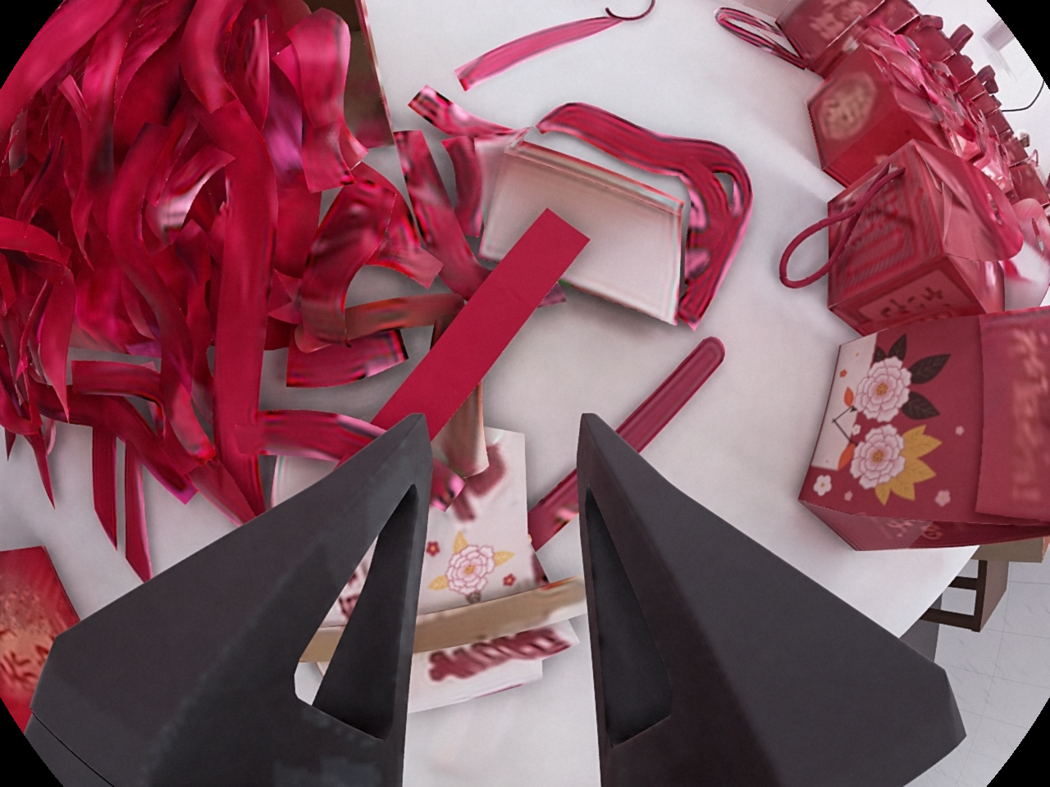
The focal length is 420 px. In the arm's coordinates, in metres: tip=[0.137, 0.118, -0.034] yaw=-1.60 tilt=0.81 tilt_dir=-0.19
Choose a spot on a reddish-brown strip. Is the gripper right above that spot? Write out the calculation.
Reddish-brown strip: at (470, 452)
Spot straight below the gripper: (486, 447)
Gap right in the picture ~ -0.006 m
Gap up in the picture ~ -0.002 m
Picture right, in the arm's axes = (cos(yaw), sin(yaw)) = (cos(-1.60), sin(-1.60)) = (-0.029, -1.000)
Picture up, in the arm's axes = (-sin(yaw), cos(yaw)) = (1.000, -0.029)
Move = gap right * picture right + gap up * picture up = -0.006 * (-0.029, -1.000) + (-0.002) * (1.000, -0.029) = (-0.002, 0.006) m
Goal = tip + move = (0.137, 0.118) + (-0.002, 0.006) = (0.135, 0.124) m
Distance to move = sqrt((-0.002)**2 + 0.006**2) = 0.006 m
Lined up (within 0.02 m)? 0.006 < 0.02, so yes
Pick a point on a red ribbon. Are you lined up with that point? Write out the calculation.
Red ribbon: at (238, 336)
Spot straight below the gripper: (486, 447)
Gap right in the picture ~ -0.088 m
Gap up in the picture ~ 0.033 m
Picture right, in the arm's axes = (cos(yaw), sin(yaw)) = (cos(-1.60), sin(-1.60)) = (-0.029, -1.000)
Picture up, in the arm's axes = (-sin(yaw), cos(yaw)) = (1.000, -0.029)
Move = gap right * picture right + gap up * picture up = -0.088 * (-0.029, -1.000) + 0.033 * (1.000, -0.029) = (0.036, 0.087) m
Goal = tip + move = (0.137, 0.118) + (0.036, 0.087) = (0.173, 0.205) m
Distance to move = sqrt(0.036**2 + 0.087**2) = 0.094 m
Lined up (within 0.02 m)? 0.094 >= 0.02, so no
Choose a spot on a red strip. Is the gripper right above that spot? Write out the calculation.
Red strip: at (543, 261)
Spot straight below the gripper: (486, 447)
Gap right in the picture ~ 0.018 m
Gap up in the picture ~ 0.064 m
Picture right, in the arm's axes = (cos(yaw), sin(yaw)) = (cos(-1.60), sin(-1.60)) = (-0.029, -1.000)
Picture up, in the arm's axes = (-sin(yaw), cos(yaw)) = (1.000, -0.029)
Move = gap right * picture right + gap up * picture up = 0.018 * (-0.029, -1.000) + 0.064 * (1.000, -0.029) = (0.063, -0.020) m
Goal = tip + move = (0.137, 0.118) + (0.063, -0.020) = (0.200, 0.098) m
Distance to move = sqrt(0.063**2 + (-0.020)**2) = 0.066 m
Lined up (within 0.02 m)? 0.066 >= 0.02, so no
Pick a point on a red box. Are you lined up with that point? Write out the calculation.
Red box: at (887, 105)
Spot straight below the gripper: (486, 447)
Gap right in the picture ~ 0.246 m
Gap up in the picture ~ 0.207 m
Picture right, in the arm's axes = (cos(yaw), sin(yaw)) = (cos(-1.60), sin(-1.60)) = (-0.029, -1.000)
Picture up, in the arm's axes = (-sin(yaw), cos(yaw)) = (1.000, -0.029)
Move = gap right * picture right + gap up * picture up = 0.246 * (-0.029, -1.000) + 0.207 * (1.000, -0.029) = (0.200, -0.252) m
Goal = tip + move = (0.137, 0.118) + (0.200, -0.252) = (0.337, -0.134) m
Distance to move = sqrt(0.200**2 + (-0.252)**2) = 0.322 m
Lined up (within 0.02 m)? 0.322 >= 0.02, so no
